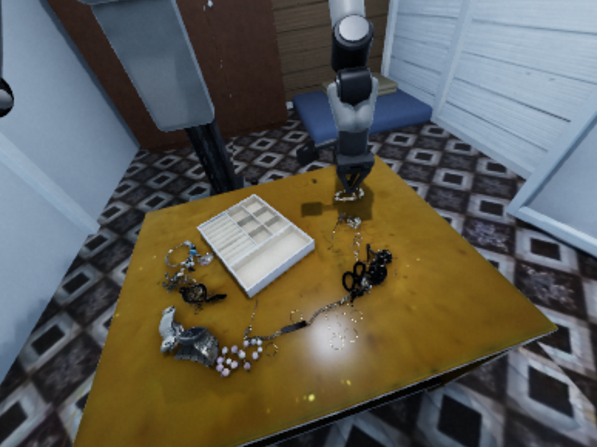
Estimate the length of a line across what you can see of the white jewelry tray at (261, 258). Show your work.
Real size ≈ 15.7 cm
Edges: (223, 262), (283, 216)
Size in pixels = √((283 − 223)² + (262 − 216)²) = 76 px
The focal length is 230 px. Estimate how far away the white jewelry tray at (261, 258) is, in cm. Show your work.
Distance from the camera = focal length × real size / size in pixels = 230 × 15.7 / 76 = 47.5 cm
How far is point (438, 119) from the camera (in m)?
1.756
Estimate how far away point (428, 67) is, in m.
1.801
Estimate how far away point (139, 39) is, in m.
0.533
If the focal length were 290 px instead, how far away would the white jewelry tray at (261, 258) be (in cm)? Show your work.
Distance from the camera = focal length × real size / size in pixels = 290 × 15.7 / 76 = 59.9 cm
